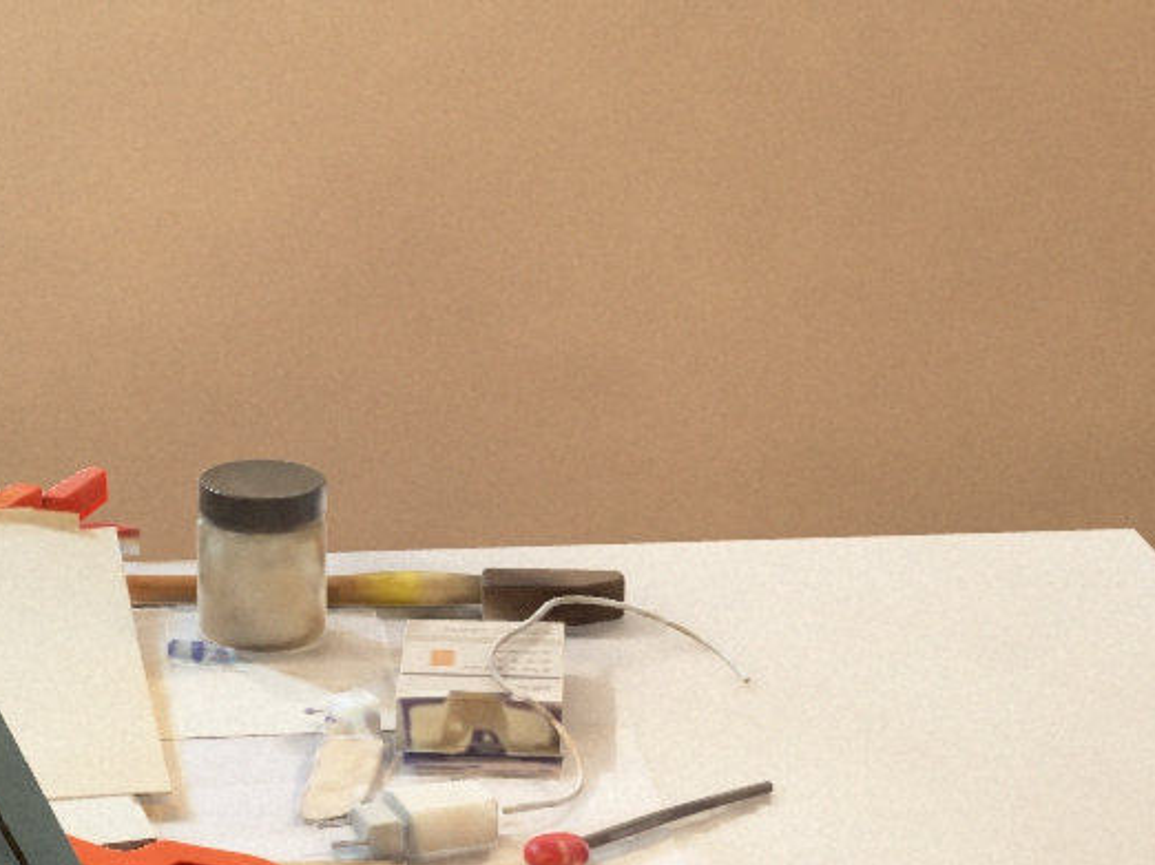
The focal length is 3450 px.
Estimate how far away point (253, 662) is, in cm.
176.1
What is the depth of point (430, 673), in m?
1.674
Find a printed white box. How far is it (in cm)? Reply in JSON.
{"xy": [450, 664], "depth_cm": 168.6}
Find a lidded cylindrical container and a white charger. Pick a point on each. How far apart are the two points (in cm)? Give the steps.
Lidded cylindrical container: at (288, 593), depth ≈ 176.2 cm
White charger: at (425, 810), depth ≈ 153.4 cm
Offset in the image plane ≈ 11.0 cm
Depth offset = 176.2 - 153.4 = 22.8 cm
Distance = √(offset in the image plane² + depth offset²) = √(11.0² + 22.8²) = 25.3 cm
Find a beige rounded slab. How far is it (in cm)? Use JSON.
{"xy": [330, 777], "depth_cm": 160.3}
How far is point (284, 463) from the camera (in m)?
1.798
